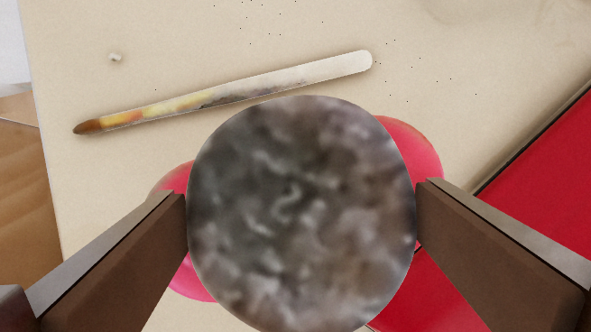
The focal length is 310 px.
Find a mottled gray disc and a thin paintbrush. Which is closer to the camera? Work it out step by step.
Mottled gray disc: pixel (300, 203), depth ≈ 8.0 cm
Thin paintbrush: pixel (357, 63), depth ≈ 20.4 cm
Compare the depths: 8.0 < 20.4
Closer to the camera: mottled gray disc
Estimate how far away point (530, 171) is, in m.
0.192
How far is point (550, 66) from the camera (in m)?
0.214
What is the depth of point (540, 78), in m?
0.214
